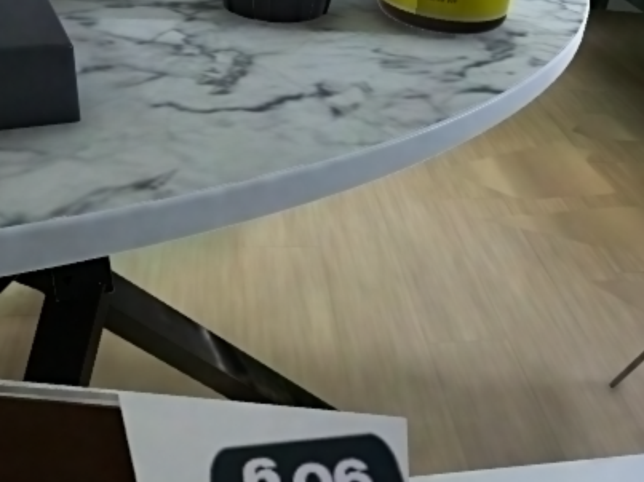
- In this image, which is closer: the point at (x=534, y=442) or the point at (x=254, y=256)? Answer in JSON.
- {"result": "point at (x=534, y=442)"}
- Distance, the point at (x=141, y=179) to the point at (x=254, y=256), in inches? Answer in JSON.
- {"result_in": 46.2}
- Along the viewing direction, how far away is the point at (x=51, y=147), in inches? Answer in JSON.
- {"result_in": 10.8}
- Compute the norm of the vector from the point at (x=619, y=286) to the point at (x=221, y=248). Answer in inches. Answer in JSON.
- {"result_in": 31.2}
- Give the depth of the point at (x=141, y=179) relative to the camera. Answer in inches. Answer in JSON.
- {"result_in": 10.3}
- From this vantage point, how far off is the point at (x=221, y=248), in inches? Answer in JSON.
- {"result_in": 56.9}
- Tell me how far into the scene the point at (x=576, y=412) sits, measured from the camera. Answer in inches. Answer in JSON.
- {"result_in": 45.8}
